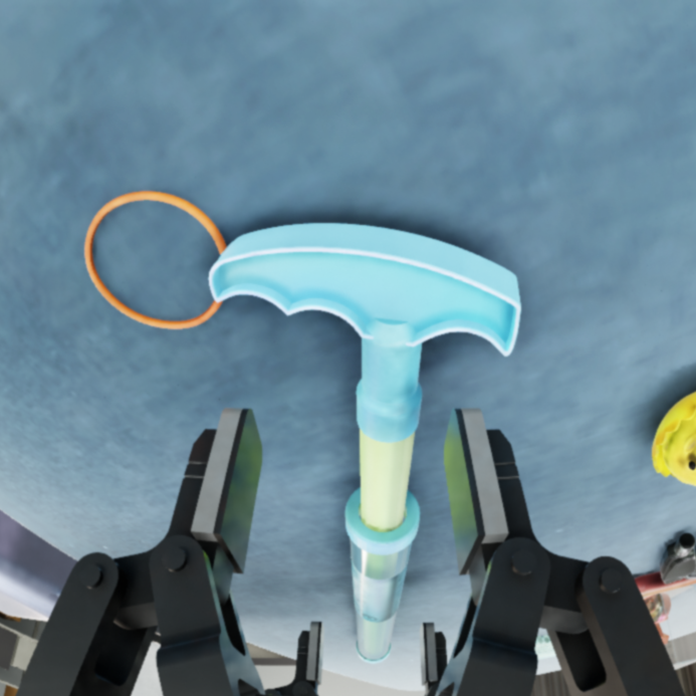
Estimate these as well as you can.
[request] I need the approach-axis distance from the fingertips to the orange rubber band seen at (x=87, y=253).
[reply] The orange rubber band seen at (x=87, y=253): 1.2 in.
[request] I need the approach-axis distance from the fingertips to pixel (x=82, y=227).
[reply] Pixel (x=82, y=227): 1.3 in.
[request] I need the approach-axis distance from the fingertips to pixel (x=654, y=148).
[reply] Pixel (x=654, y=148): 1.2 in.
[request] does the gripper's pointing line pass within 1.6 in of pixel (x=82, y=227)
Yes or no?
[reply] No.
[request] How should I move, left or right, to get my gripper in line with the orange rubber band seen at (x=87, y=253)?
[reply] From what I can see, left.
